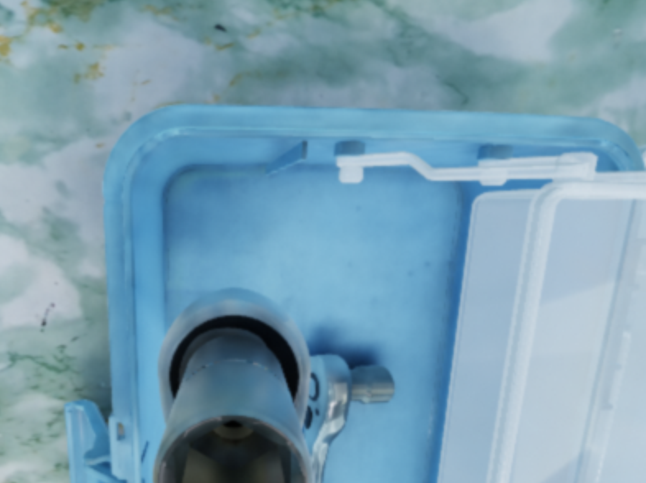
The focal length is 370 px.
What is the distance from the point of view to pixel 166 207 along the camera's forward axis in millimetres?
154

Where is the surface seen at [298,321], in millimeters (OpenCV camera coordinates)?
(-17, 41, 180)

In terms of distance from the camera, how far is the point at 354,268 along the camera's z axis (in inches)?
7.35

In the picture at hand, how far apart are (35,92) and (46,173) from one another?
3.3cm

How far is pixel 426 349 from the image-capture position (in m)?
0.20

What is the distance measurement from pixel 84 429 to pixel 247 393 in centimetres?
15.2

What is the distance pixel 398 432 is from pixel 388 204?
0.12 metres

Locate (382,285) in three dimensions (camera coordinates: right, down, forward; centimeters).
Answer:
(2.2, 2.4, 19.3)

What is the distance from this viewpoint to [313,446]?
0.552 feet

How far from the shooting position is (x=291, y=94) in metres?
0.17

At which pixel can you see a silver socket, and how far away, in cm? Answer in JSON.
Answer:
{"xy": [252, 436], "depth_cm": 4.8}

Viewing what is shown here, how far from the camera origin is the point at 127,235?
0.09 meters

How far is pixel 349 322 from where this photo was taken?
0.620 feet

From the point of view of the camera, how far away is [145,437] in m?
0.11

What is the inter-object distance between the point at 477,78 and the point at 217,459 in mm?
202
